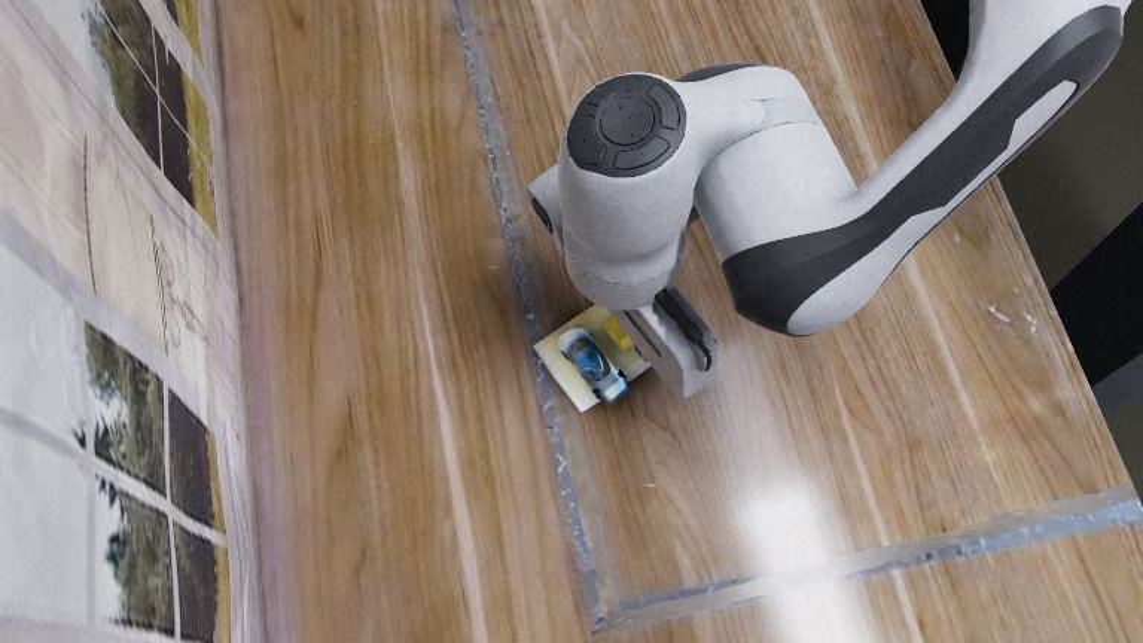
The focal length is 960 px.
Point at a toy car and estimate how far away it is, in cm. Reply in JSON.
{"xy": [596, 366], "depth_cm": 83.6}
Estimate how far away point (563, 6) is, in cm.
102.4
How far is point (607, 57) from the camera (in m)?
0.997
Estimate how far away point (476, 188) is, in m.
0.941
